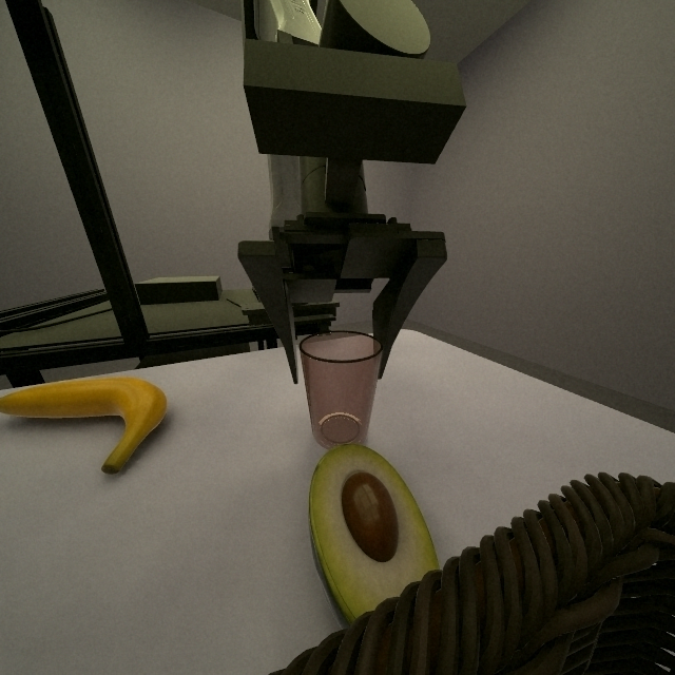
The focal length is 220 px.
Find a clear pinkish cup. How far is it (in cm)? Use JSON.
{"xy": [345, 411], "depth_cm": 17.2}
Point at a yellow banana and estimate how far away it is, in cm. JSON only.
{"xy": [142, 404], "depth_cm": 20.7}
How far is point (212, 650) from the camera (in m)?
0.10
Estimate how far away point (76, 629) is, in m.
0.10
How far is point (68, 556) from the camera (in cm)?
12.7
